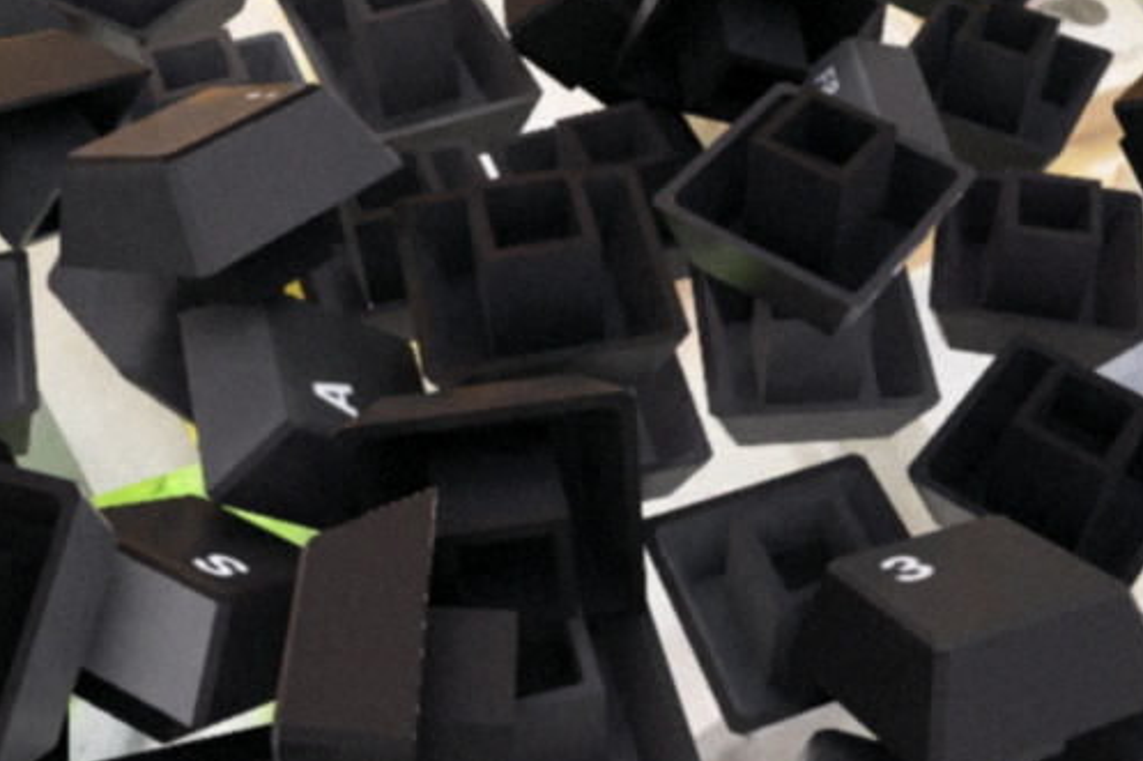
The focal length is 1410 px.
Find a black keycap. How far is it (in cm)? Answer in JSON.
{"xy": [518, 302], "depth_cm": 9.5}
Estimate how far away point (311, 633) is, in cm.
7.3
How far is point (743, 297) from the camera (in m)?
0.12
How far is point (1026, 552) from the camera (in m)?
0.09
